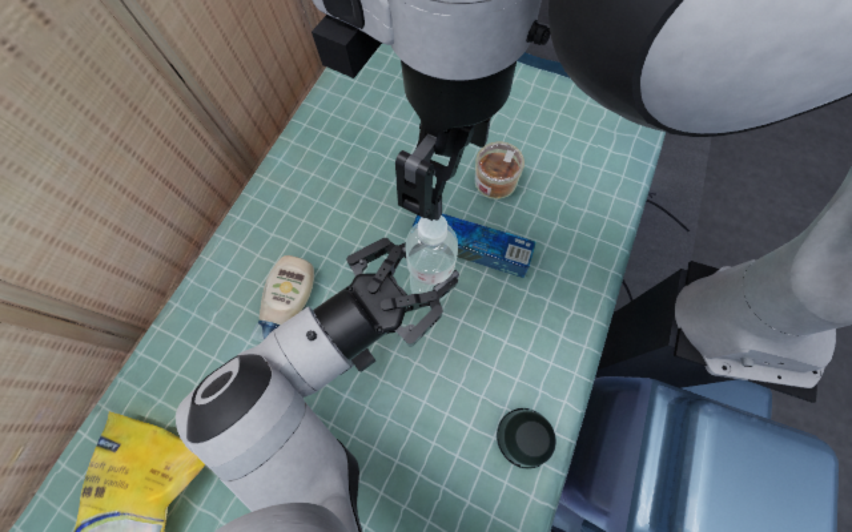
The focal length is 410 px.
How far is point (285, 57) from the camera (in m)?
1.11
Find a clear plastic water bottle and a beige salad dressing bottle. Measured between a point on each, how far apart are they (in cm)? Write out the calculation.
Clear plastic water bottle: pixel (425, 273), depth ≈ 46.6 cm
Beige salad dressing bottle: pixel (292, 293), depth ≈ 67.4 cm
Gap in the image plane ≈ 22.1 cm
Depth gap = 67.4 - 46.6 = 20.8 cm
Total distance = √(gap in the image plane² + depth gap²) = √(22.1² + 20.8²) = 30.3 cm
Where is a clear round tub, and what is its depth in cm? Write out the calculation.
Location: (505, 190)
Edges: (475, 183), (513, 190)
Apparent span = √((513 - 475)² + (190 - 183)²) = 39 px
Real span ≈ 7.1 cm
Depth = focal length × real span / apparent span = 410 × 7.1 / 39 = 74.6 cm
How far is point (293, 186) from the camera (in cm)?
79.7
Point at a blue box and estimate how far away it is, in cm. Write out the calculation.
Location: (498, 246)
Edges: (478, 263), (489, 227)
Apparent span = √((489 - 478)² + (263 - 227)²) = 38 px
Real span ≈ 6.4 cm
Depth = focal length × real span / apparent span = 410 × 6.4 / 38 = 69.1 cm
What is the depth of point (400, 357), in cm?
67.1
